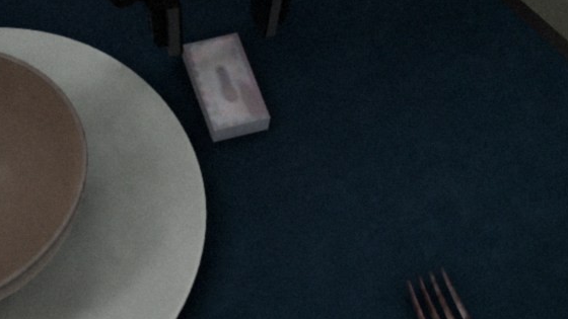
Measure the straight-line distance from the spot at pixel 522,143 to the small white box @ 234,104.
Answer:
15.9 centimeters
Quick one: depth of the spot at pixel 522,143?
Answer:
38.4 centimeters
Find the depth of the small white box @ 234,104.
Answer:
36.0 centimeters
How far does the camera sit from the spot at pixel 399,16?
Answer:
41.9 centimeters
